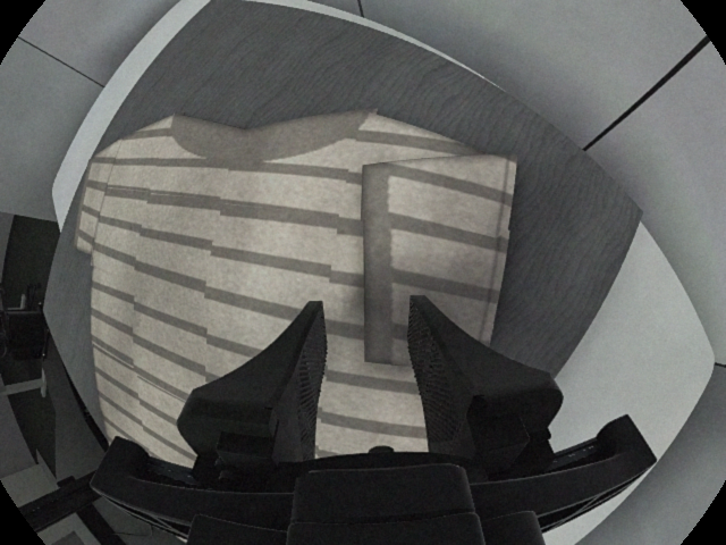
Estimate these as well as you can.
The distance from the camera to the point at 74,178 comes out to 14.0 inches.
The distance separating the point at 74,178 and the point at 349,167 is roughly 25.1 inches.
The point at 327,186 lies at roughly 5.9 inches from the camera.
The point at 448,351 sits 2.8 inches from the camera.
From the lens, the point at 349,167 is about 5.8 inches away.
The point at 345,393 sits 5.7 inches from the camera.
